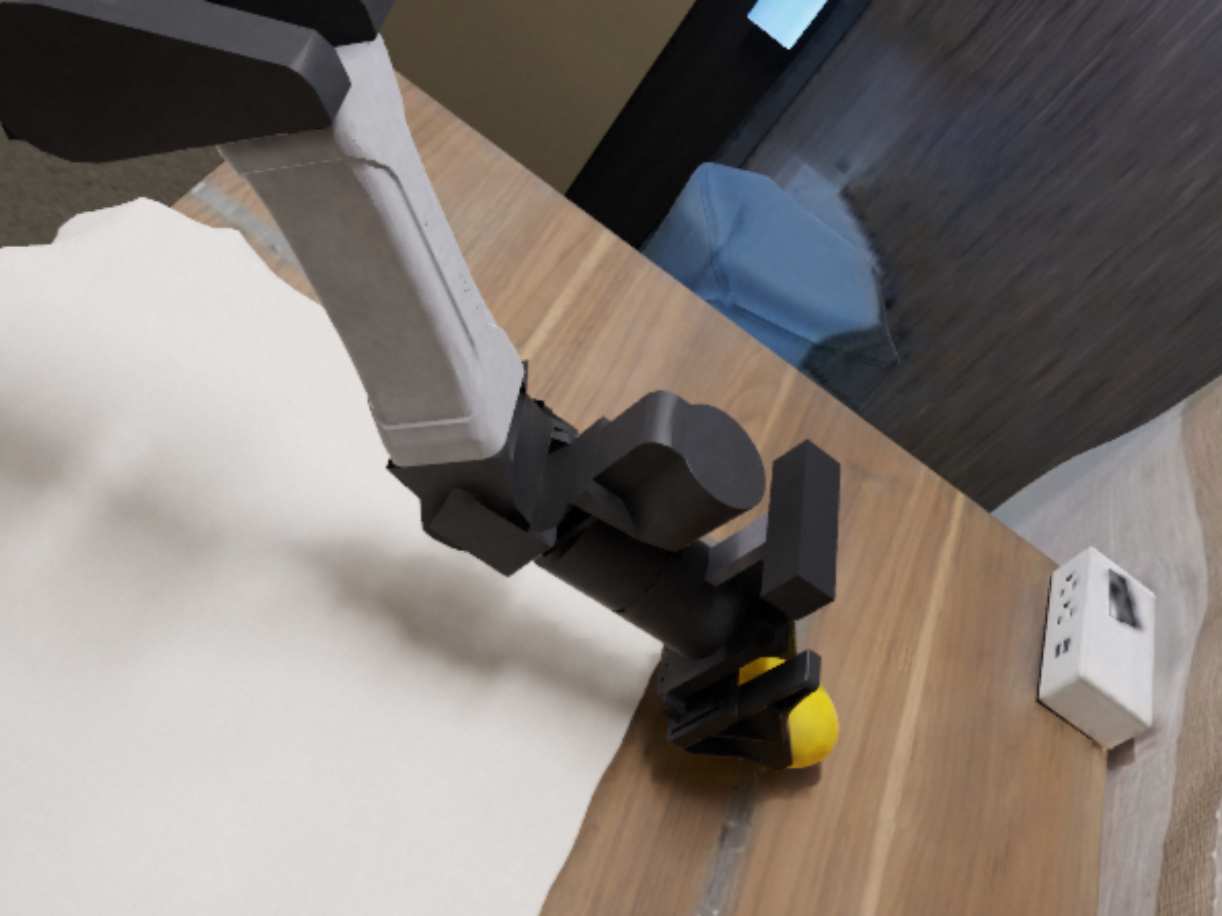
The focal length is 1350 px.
- I need the width of the white power outlet box.
(A) 3.4 inches (B) 5.7 inches
- A
- How much does the white power outlet box measure along its longest side?
(A) 5.9 inches (B) 12.4 inches (C) 26.1 inches
- A
- depth from camera for the white power outlet box
(A) 37.8 inches (B) 55.1 inches
- A
